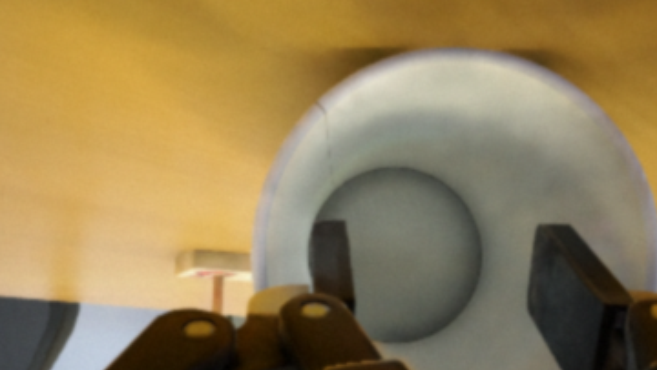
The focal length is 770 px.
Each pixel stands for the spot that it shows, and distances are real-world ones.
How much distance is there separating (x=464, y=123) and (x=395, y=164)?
57 mm

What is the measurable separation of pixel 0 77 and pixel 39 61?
0.02 meters

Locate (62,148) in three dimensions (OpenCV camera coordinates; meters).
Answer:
(-0.090, -0.012, 0.256)

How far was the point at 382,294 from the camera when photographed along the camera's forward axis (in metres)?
0.26

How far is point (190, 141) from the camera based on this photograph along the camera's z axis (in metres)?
0.24

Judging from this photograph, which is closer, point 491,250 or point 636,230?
point 636,230

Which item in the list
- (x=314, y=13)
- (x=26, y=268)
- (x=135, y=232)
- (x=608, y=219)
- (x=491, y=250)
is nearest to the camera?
(x=314, y=13)

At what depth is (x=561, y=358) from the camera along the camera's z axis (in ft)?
0.50

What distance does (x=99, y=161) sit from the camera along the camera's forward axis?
0.27m

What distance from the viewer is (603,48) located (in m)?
0.17

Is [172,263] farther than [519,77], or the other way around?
[172,263]

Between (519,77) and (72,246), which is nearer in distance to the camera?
(519,77)

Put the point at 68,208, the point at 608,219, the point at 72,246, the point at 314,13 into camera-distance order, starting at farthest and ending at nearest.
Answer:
1. the point at 72,246
2. the point at 68,208
3. the point at 608,219
4. the point at 314,13

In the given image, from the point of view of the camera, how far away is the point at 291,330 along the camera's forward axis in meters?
0.12

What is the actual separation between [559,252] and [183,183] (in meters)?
0.18

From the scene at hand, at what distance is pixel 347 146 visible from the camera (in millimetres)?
216

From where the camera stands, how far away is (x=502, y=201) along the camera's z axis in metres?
0.24

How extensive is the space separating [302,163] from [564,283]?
0.217ft

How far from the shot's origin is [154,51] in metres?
0.17

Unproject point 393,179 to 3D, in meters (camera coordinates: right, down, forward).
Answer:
(0.023, -0.002, 0.268)

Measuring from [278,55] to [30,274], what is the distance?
56.2 centimetres

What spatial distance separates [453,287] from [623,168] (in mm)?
104

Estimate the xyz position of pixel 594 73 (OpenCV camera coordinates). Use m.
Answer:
(0.063, -0.026, 0.185)
